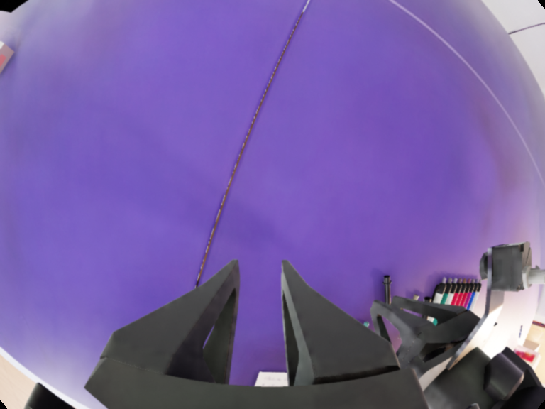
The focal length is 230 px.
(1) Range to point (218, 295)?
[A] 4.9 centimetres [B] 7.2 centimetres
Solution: B
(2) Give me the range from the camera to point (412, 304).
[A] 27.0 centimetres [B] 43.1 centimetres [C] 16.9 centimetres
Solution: C
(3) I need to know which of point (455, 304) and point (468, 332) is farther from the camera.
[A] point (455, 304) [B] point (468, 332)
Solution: A
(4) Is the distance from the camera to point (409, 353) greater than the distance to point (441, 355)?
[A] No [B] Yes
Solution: B
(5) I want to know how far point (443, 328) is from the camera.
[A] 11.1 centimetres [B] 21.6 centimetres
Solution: A
